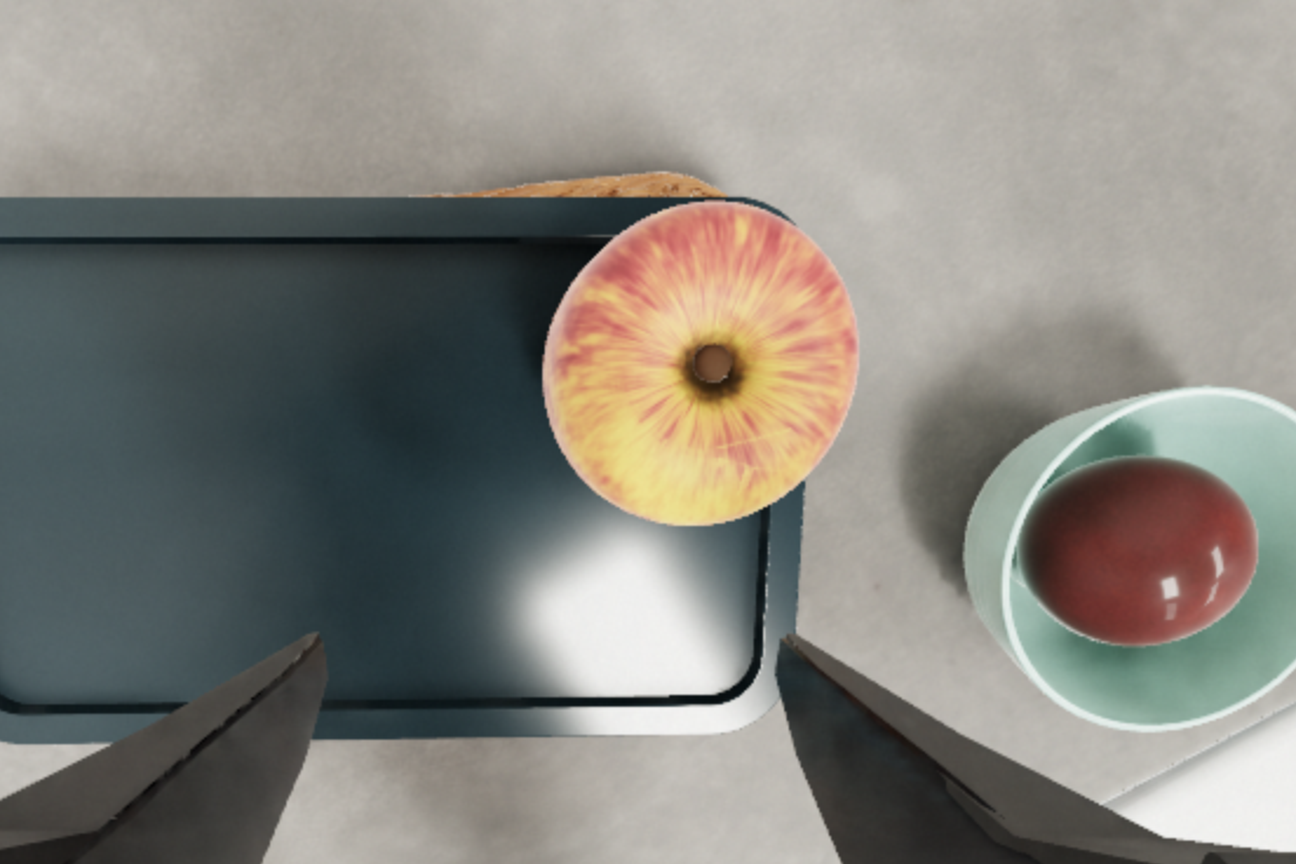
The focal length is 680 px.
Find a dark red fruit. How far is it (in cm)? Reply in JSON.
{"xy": [1144, 552], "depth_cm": 22.1}
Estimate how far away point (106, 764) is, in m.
0.084
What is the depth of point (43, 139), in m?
0.254
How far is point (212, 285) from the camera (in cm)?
19.6
